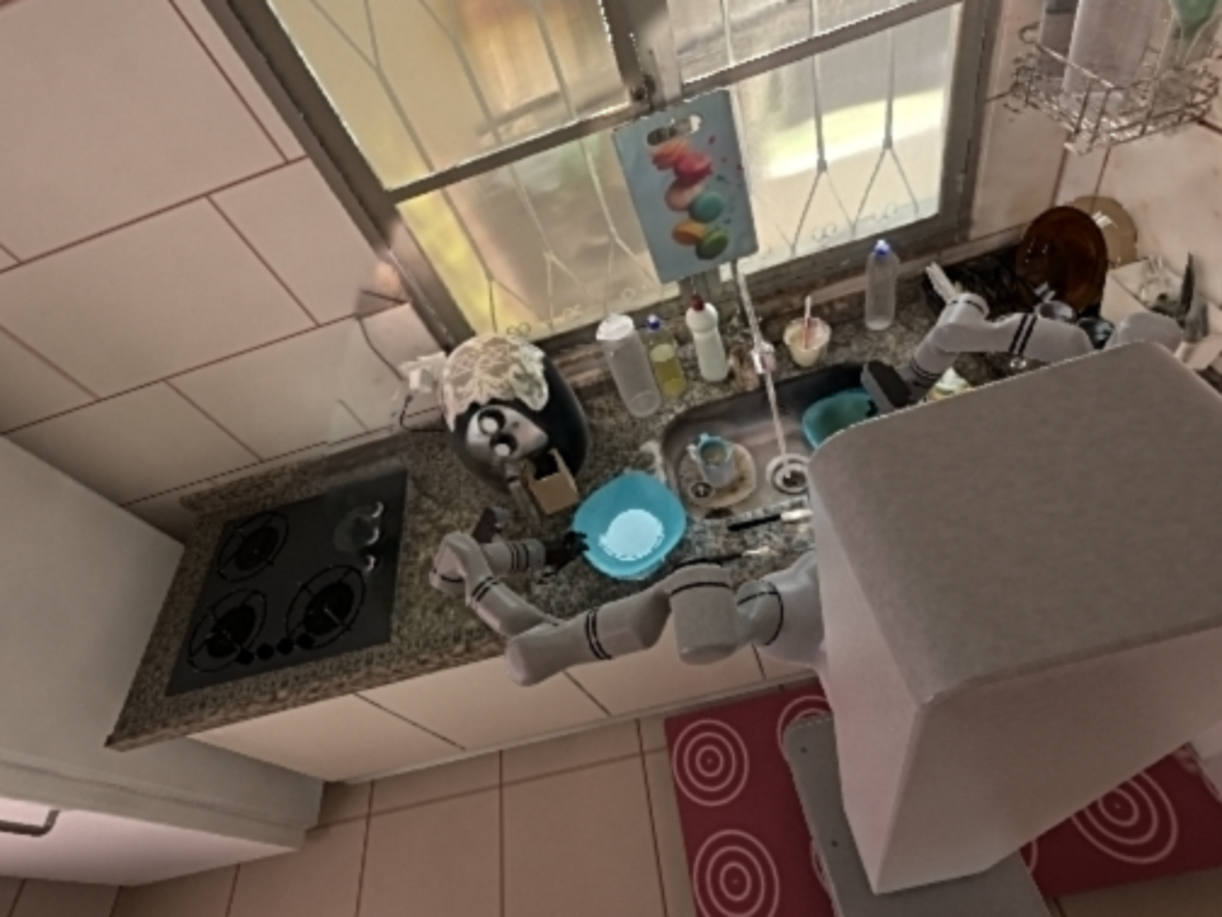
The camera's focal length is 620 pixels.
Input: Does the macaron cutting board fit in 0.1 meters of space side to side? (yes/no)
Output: No
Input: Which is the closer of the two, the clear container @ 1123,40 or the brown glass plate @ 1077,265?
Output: The clear container
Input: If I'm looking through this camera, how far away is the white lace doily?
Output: Approx. 1.26 meters
